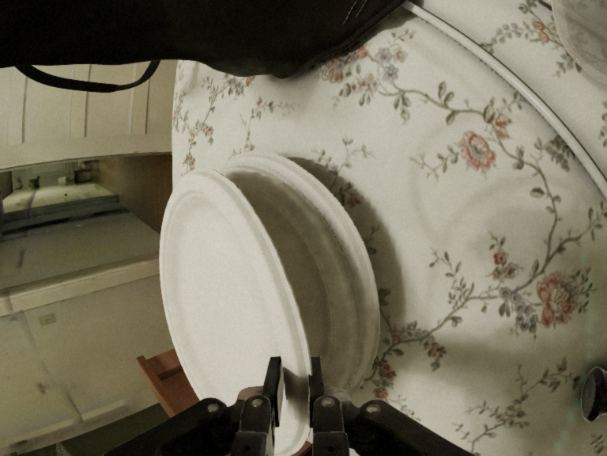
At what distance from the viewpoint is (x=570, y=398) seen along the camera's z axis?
10.8 cm

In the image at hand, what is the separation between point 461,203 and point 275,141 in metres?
0.173

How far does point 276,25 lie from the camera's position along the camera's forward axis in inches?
6.67

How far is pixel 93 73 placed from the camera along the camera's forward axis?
1.033 metres

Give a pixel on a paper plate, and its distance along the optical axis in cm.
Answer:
(284, 165), 20.3 cm

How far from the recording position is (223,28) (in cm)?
14.8

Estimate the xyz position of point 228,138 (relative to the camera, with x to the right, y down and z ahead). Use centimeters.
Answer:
(-8.6, -10.2, 30.3)

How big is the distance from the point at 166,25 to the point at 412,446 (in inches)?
9.35

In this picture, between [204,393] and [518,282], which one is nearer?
[518,282]

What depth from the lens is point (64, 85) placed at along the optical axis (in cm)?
20.5

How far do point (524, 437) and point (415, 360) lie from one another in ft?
0.396

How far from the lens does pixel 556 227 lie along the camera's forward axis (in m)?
0.120

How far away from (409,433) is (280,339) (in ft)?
0.254

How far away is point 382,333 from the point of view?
0.695ft

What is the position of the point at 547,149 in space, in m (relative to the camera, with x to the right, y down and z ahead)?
(0.148, -0.048, 0.121)

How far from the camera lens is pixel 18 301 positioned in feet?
3.133

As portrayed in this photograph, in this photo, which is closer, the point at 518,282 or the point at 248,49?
the point at 518,282

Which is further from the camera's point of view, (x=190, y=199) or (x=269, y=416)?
(x=190, y=199)

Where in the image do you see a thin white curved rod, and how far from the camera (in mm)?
(511, 79), 122 mm
